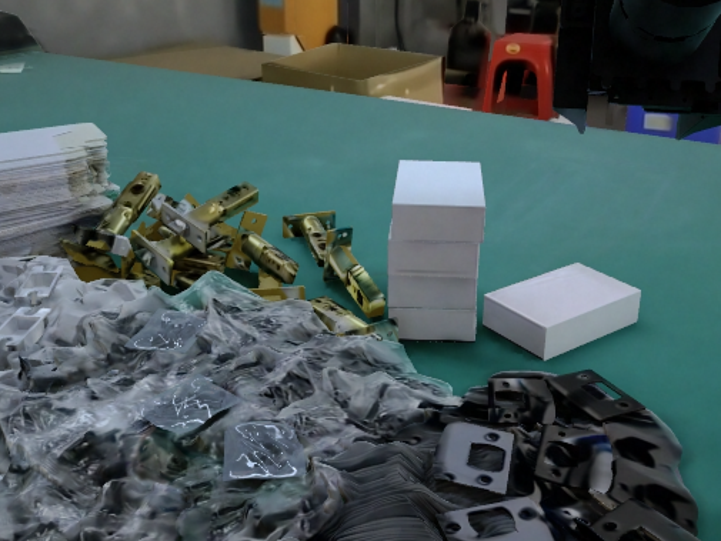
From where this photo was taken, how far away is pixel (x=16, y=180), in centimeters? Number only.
75.3
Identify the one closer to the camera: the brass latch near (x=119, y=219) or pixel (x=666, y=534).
pixel (x=666, y=534)
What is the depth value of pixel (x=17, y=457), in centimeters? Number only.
51.4
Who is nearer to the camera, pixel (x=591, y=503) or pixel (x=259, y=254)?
pixel (x=591, y=503)
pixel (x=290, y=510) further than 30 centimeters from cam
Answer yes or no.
Yes
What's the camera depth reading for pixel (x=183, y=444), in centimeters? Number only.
51.7
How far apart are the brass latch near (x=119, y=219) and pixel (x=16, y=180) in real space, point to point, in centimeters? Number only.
9.9
